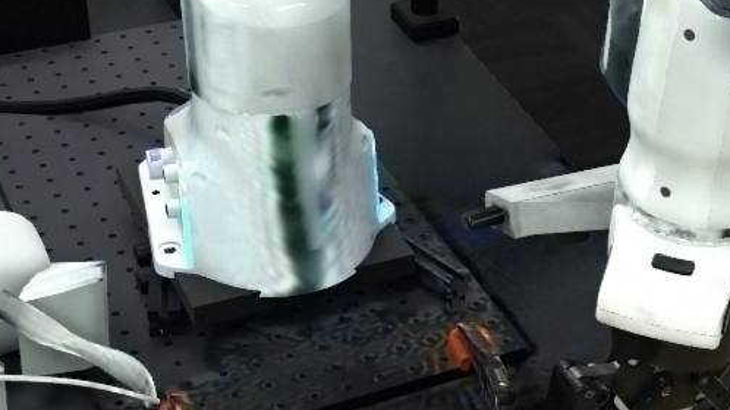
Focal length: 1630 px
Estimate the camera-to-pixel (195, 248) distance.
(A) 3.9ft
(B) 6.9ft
(A) 3.9ft
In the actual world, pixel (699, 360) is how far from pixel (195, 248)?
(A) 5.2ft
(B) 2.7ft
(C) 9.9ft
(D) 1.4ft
(D) 1.4ft
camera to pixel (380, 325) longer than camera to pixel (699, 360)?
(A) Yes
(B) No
(A) Yes
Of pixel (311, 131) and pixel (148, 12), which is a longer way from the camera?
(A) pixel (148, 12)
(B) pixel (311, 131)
(A) pixel (148, 12)
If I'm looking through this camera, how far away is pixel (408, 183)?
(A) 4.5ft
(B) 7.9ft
(A) 4.5ft
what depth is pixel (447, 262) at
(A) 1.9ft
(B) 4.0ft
(B) 4.0ft
